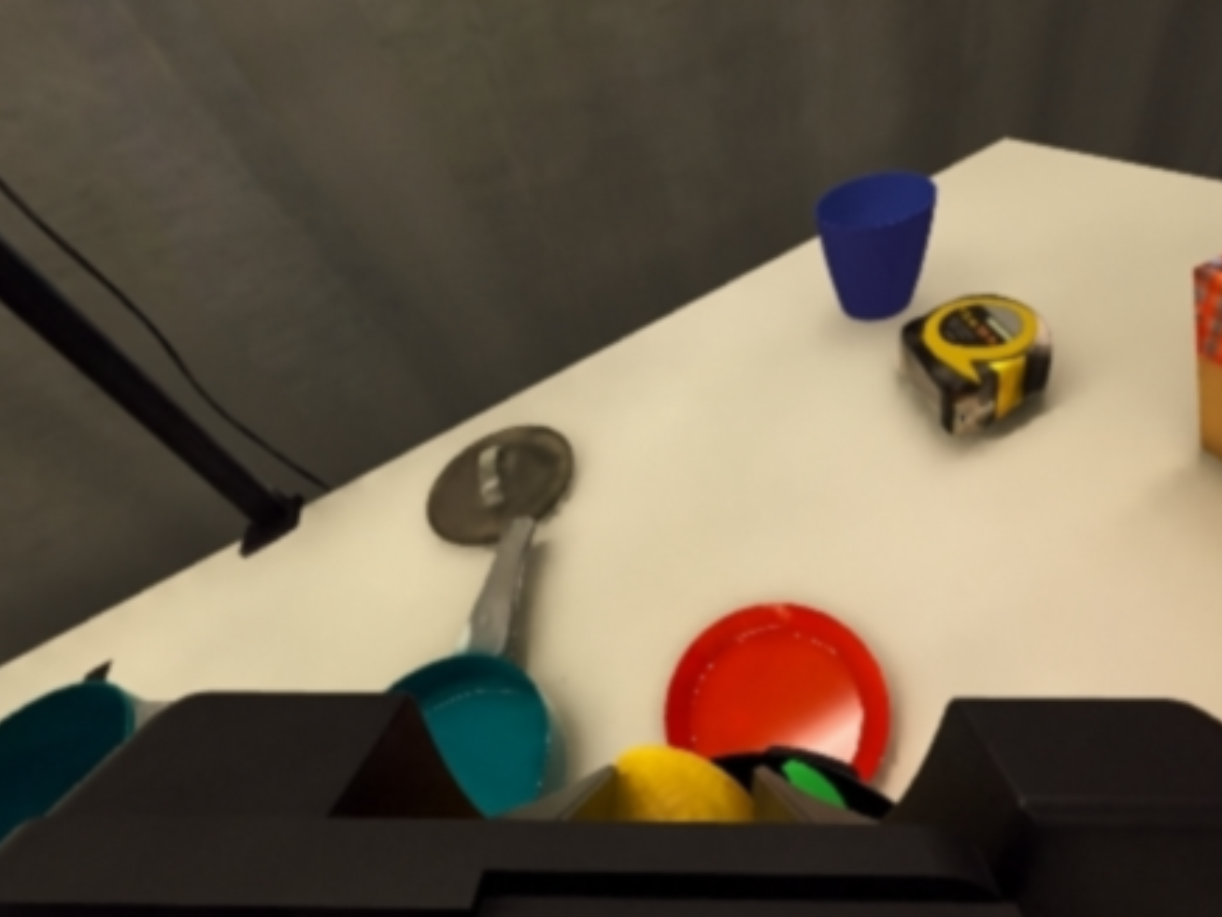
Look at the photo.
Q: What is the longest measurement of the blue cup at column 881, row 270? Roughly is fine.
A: Around 0.10m.
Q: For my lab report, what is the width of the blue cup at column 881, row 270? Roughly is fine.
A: Around 0.07m.
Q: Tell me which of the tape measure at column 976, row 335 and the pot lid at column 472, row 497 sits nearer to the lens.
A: The tape measure.
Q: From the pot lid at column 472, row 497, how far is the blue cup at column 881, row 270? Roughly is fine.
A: Around 0.32m.
